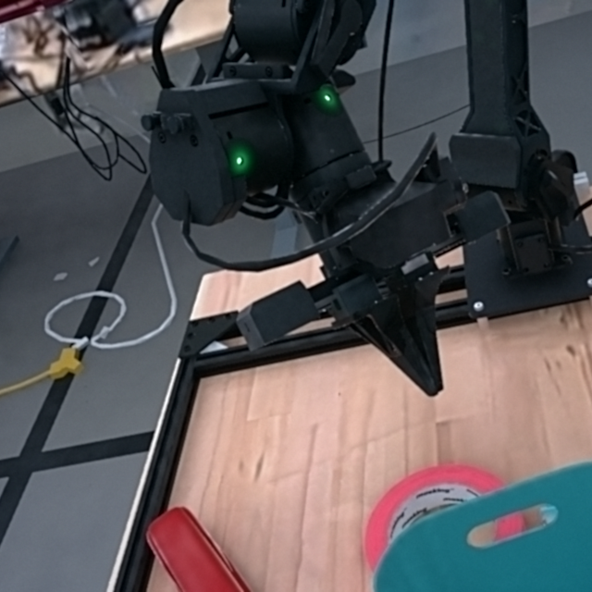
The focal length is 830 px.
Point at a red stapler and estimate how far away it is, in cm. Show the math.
Pixel: (200, 564)
Edge pixels: (172, 579), (218, 545)
Size in the image = √((218 - 172)² + (579 - 545)²) = 57 px
Real size ≈ 4.4 cm
Distance from the camera = focal length · real size / size in the image = 830 · 4.4 / 57 = 64.1 cm
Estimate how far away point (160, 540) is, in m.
0.654
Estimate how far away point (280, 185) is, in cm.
49.6
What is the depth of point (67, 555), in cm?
190.7
